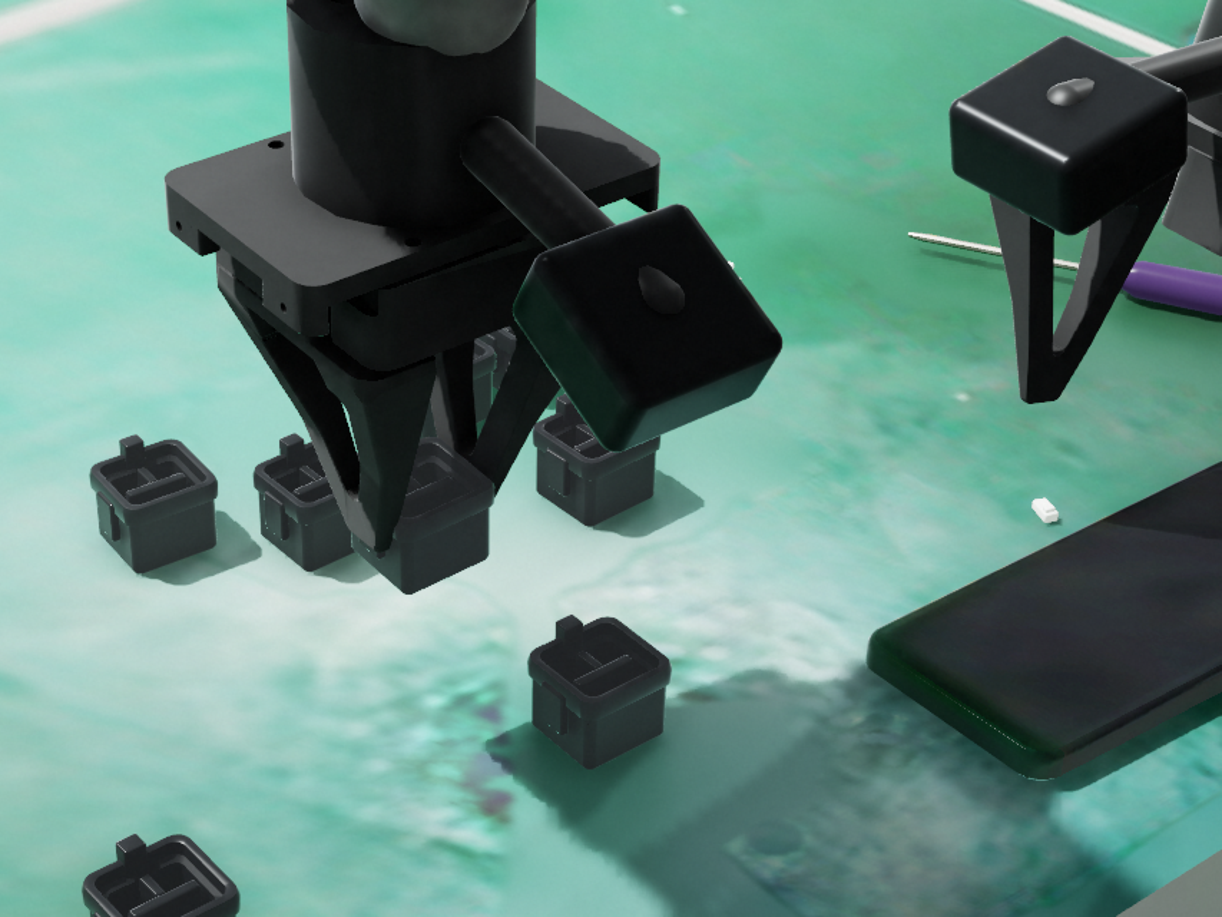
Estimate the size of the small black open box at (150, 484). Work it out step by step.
True size ≈ 3.9 cm
Opposite edges: (134, 434), (176, 561)
Apparent size = √((176 − 134)² + (561 − 434)²) = 134 px
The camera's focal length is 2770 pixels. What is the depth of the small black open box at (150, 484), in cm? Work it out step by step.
Depth = focal length × true size ÷ apparent size = 2770 × 3.9 ÷ 134 = 80.6 cm
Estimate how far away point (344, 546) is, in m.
0.806
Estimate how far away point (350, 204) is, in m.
0.627
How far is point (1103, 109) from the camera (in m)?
0.654
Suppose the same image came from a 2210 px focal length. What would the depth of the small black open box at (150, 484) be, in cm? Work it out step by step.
Depth = focal length × true size ÷ apparent size = 2210 × 3.9 ÷ 134 = 64.3 cm
